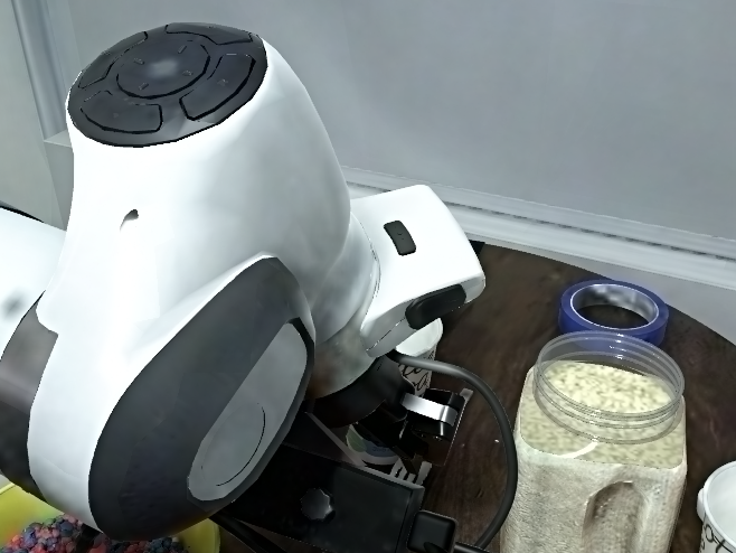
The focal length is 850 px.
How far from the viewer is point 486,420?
71.5cm

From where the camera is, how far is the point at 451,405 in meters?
0.47

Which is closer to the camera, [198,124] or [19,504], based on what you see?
[198,124]

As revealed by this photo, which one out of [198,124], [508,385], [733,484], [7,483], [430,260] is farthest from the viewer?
[508,385]

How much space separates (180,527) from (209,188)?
12.0 cm

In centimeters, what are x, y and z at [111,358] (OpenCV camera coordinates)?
(-8.0, 2.6, 26.1)

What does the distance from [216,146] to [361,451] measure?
44.3cm

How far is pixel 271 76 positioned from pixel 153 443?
124 millimetres

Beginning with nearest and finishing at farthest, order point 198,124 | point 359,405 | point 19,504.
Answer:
point 198,124
point 359,405
point 19,504

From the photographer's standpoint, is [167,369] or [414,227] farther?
[414,227]

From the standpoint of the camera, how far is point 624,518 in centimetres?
53.2

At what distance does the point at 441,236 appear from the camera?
40.5 centimetres

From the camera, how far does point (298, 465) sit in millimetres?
381

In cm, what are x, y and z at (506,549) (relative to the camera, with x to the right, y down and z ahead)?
(9.1, 18.0, 55.9)

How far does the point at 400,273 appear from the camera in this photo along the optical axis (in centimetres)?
39.0

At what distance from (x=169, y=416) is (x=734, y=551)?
0.34 metres

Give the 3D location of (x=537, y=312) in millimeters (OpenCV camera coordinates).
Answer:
(168, 37, 857)

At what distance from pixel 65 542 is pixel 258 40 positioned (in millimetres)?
398

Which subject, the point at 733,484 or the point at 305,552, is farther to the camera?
the point at 305,552

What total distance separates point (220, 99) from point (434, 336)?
1.337 feet

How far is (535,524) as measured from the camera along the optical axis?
1.752 feet

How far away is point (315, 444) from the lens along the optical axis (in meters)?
0.39

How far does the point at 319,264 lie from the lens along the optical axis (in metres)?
0.33
